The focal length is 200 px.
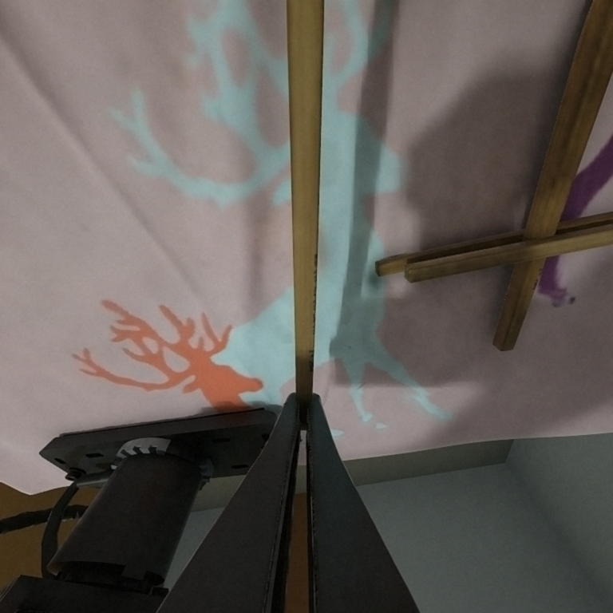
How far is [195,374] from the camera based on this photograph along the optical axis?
0.464 ft

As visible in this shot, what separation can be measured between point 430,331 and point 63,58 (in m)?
0.200

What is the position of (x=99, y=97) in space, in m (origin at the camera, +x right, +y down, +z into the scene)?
(-0.076, -0.076, 0.074)

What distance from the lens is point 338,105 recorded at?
2.93 inches

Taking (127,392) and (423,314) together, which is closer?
(423,314)

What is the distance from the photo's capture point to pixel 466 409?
0.160 m

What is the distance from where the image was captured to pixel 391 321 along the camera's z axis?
0.403ft

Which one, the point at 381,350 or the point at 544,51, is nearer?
the point at 544,51

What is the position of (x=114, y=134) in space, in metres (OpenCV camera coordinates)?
(-0.074, -0.066, 0.078)

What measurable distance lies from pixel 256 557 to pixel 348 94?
13.0 centimetres

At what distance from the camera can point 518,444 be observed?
4.137 feet

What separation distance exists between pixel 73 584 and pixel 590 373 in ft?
1.059

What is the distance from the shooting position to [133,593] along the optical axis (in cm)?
10.9

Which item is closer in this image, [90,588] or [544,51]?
[544,51]

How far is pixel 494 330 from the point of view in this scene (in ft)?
0.409

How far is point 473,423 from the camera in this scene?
168mm

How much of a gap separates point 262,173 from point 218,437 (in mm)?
173
